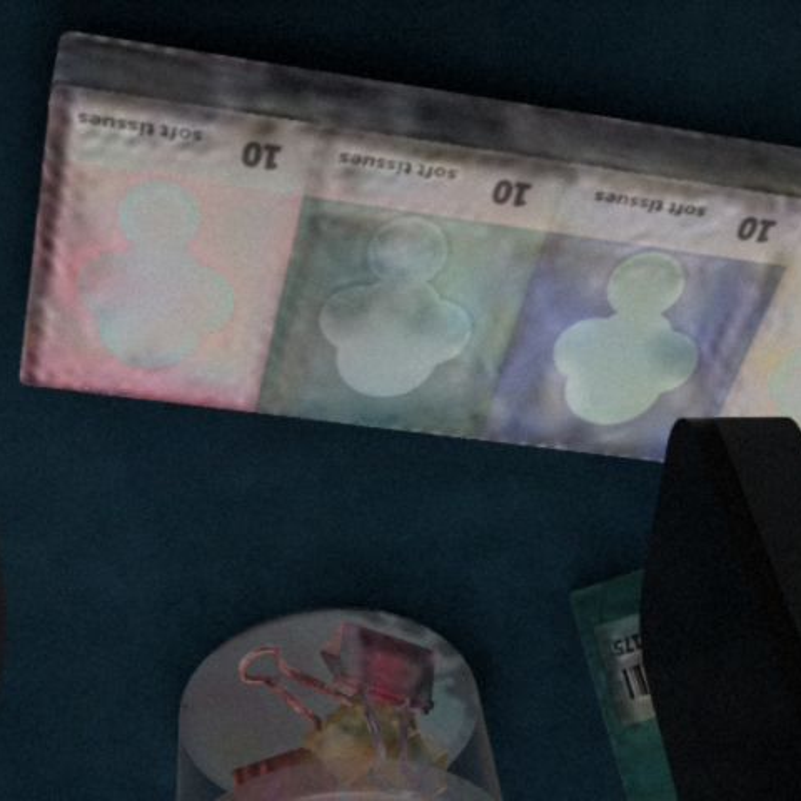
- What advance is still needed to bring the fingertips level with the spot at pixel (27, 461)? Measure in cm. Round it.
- approximately 24cm
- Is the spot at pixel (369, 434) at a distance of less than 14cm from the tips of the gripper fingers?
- no
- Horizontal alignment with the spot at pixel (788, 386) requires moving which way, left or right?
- right
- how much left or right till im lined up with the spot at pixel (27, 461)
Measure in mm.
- 78mm left
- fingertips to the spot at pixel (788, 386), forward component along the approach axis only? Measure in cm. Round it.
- approximately 22cm
